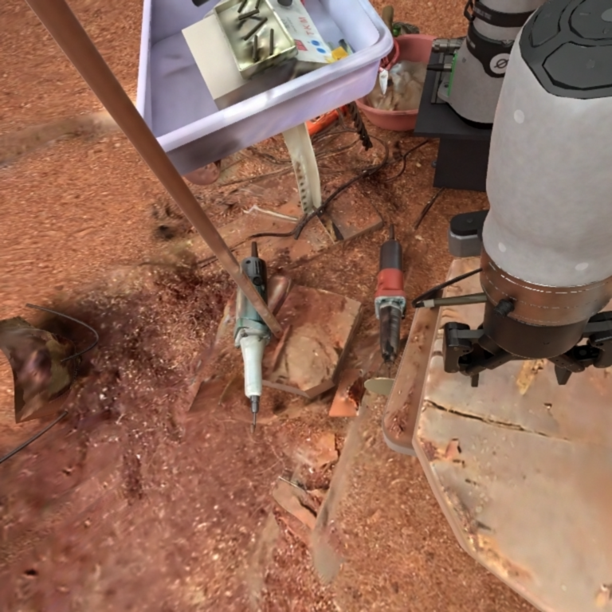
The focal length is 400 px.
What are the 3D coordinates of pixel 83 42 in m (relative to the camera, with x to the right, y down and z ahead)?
(-0.139, -0.165, 0.251)

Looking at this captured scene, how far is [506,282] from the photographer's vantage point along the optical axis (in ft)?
0.872

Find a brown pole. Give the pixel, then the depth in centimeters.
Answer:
(55, 20), 23.5 centimeters

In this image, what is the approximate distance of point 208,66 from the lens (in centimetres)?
49.7

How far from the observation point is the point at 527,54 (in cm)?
17.7

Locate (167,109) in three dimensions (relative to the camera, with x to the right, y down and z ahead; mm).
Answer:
(-206, -292, 596)

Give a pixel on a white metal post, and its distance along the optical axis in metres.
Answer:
(306,190), 0.910 metres

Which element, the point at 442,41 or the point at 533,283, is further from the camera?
the point at 442,41

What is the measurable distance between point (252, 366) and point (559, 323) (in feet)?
1.757

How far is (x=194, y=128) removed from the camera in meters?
0.469

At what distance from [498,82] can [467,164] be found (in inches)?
9.24

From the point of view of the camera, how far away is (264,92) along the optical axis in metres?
0.468

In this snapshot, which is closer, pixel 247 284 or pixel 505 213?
pixel 505 213

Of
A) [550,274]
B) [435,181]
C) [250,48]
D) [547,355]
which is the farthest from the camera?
[435,181]

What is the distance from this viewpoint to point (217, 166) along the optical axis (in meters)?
1.044

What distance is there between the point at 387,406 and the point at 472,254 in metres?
0.268

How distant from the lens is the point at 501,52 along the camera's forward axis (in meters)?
0.616

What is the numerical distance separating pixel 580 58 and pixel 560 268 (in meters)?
0.112

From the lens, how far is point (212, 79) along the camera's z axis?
48.7cm
